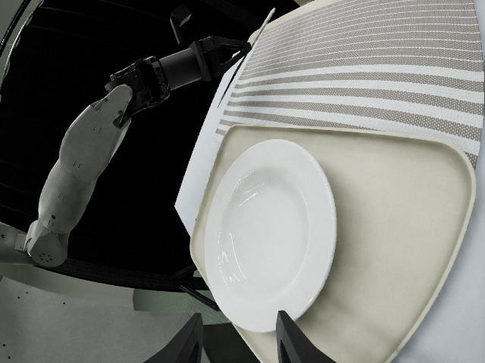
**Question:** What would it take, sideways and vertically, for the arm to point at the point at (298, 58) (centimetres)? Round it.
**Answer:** Right by 9 centimeters and up by 21 centimeters

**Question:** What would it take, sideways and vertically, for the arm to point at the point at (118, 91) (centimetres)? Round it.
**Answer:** Left by 17 centimeters and up by 15 centimeters

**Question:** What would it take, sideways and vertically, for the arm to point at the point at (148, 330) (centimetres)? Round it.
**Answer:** Left by 16 centimeters and down by 23 centimeters

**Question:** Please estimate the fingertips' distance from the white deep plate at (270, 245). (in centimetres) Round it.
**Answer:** Approximately 14 centimeters

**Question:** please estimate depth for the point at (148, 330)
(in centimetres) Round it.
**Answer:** Approximately 27 centimeters

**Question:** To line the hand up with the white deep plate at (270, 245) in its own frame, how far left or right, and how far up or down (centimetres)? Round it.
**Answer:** Right by 3 centimeters and down by 3 centimeters

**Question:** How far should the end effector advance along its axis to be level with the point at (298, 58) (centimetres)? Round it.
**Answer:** Approximately 25 centimeters

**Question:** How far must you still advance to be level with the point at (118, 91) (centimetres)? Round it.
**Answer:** Approximately 19 centimeters

